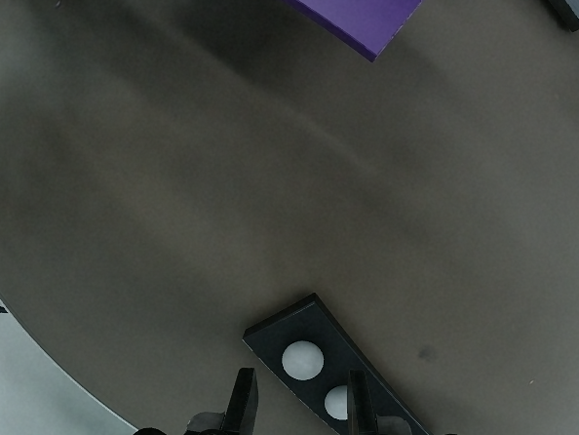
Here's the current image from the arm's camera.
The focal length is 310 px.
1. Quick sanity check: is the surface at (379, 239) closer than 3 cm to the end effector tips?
no
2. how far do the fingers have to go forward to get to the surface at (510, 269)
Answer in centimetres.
3.4 cm
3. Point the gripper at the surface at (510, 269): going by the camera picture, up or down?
up
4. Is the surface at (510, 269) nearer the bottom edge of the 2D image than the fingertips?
no
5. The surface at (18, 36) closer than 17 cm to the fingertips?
no
